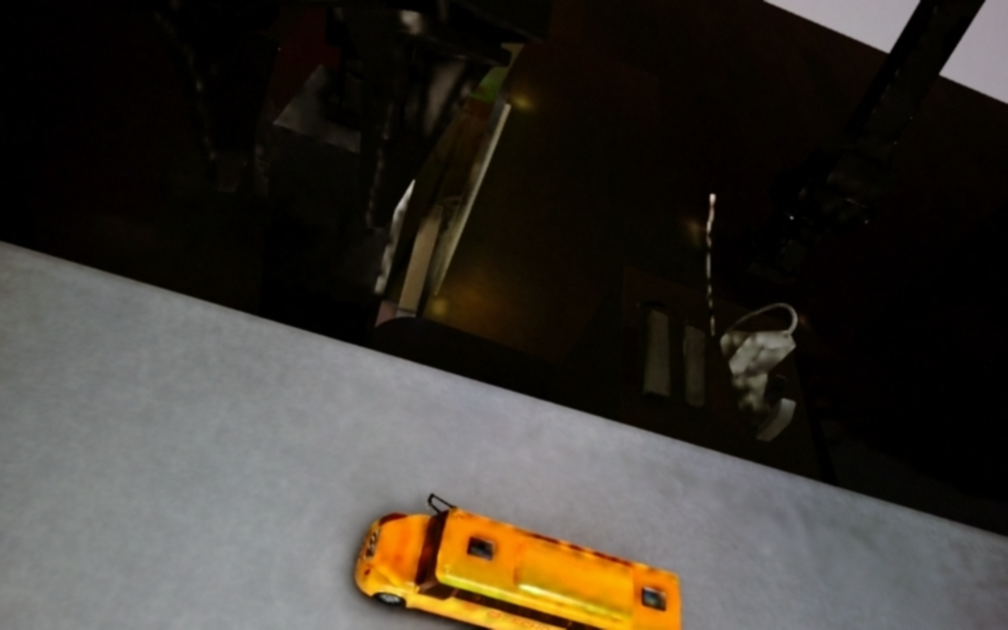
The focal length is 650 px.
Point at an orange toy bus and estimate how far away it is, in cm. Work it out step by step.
Pixel: (442, 561)
Edge pixels: (365, 539), (680, 610)
Apparent size = √((680 - 365)² + (610 - 539)²) = 323 px
Physical size ≈ 19.3 cm
Distance = focal length × physical size / apparent size = 650 × 19.3 / 323 = 38.8 cm
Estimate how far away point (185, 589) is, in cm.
36.5
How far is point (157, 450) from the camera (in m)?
0.41
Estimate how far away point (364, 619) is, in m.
0.38
